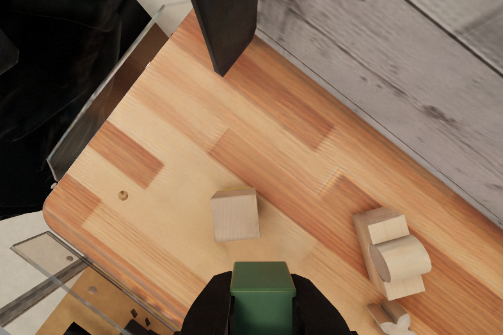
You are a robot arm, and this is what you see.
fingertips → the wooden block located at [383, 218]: 12 centimeters
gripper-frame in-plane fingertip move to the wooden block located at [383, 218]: Right by 10 centimeters, then up by 2 centimeters
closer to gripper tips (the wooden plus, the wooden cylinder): The wooden cylinder
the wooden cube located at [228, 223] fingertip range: 5 centimeters
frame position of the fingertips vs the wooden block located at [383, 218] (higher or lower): Lower
